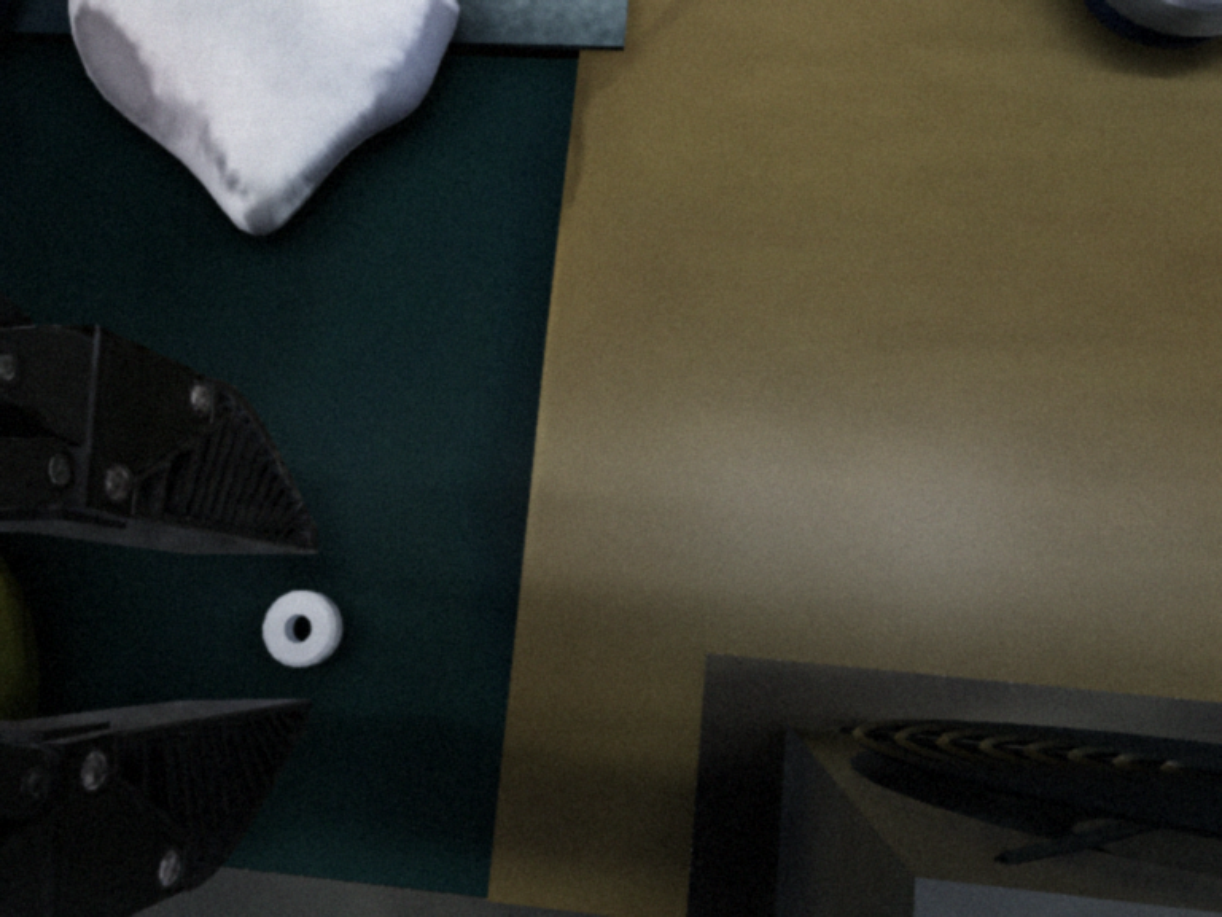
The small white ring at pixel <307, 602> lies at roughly 21.2 cm from the camera.
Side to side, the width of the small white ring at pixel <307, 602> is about 1.6 cm.
